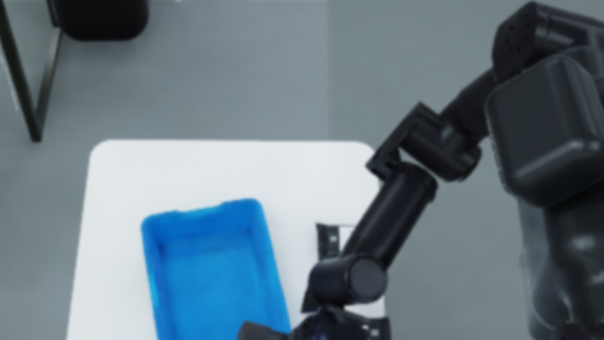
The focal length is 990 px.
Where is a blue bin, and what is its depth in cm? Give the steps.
Pixel: (194, 251)
Endpoints: (151, 294), (277, 271)
Size in the image = √((277 − 151)² + (294 − 271)²) = 128 px
True size ≈ 23.9 cm
Distance from the camera = focal length × true size ÷ size in the image = 990 × 23.9 ÷ 128 = 184.9 cm
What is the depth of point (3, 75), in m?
3.168
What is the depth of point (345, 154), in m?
2.041
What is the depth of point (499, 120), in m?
1.100
